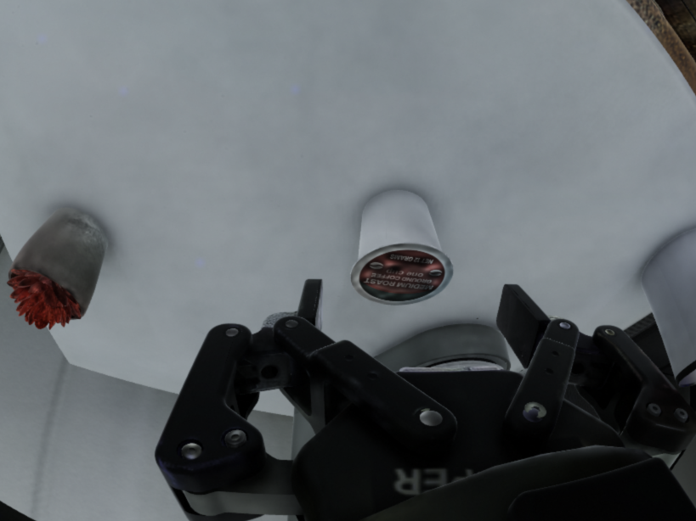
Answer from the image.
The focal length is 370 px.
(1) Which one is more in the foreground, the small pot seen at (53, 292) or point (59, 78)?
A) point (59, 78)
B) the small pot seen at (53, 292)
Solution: A)
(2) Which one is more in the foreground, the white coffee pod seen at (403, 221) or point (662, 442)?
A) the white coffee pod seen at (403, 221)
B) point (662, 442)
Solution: B)
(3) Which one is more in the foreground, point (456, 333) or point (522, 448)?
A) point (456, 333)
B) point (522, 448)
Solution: B)
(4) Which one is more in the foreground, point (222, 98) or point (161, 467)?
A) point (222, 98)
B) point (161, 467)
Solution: B)
